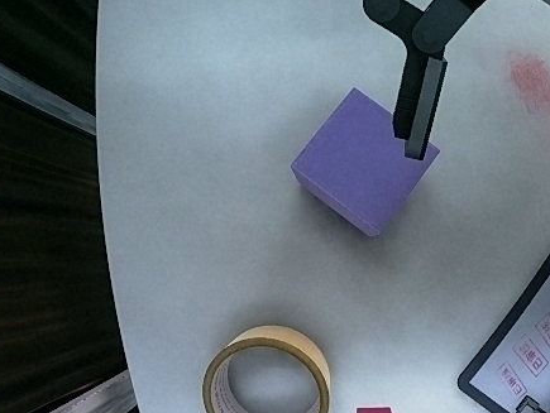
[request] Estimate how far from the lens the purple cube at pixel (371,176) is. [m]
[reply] That's 0.267 metres.
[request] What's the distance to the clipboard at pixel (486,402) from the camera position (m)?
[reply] 0.298 metres.
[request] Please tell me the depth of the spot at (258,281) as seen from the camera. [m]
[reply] Close to 0.336 metres.
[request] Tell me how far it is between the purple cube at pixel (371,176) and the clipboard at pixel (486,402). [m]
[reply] Estimated: 0.208 metres.
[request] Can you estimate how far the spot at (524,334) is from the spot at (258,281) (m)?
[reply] 0.215 metres or so.
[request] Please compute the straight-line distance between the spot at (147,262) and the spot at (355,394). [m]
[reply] Approximately 0.195 metres.
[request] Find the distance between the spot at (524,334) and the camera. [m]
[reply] About 0.299 metres from the camera.
